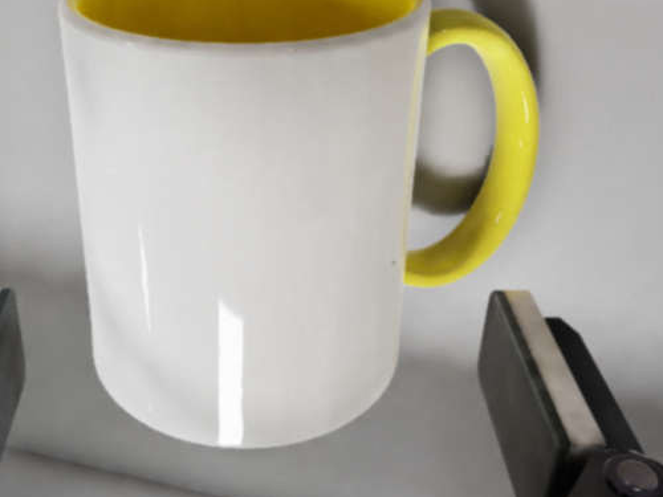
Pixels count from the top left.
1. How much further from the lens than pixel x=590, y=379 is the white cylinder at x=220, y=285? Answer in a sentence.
The offset in depth of the white cylinder at x=220, y=285 relative to pixel x=590, y=379 is 3.3 cm.
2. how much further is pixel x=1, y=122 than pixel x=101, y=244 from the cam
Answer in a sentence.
The offset in depth of pixel x=1, y=122 relative to pixel x=101, y=244 is 6.5 cm.
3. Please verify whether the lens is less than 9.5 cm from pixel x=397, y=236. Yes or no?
no
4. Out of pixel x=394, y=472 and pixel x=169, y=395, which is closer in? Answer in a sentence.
When pixel x=394, y=472 and pixel x=169, y=395 are compared by distance to the camera, the closer is pixel x=169, y=395.
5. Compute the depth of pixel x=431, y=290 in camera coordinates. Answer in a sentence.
The camera's distance to pixel x=431, y=290 comes out to 26.7 cm.
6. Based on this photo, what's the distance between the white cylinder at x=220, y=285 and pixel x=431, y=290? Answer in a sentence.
The real-world distance between the white cylinder at x=220, y=285 and pixel x=431, y=290 is approximately 10.9 cm.
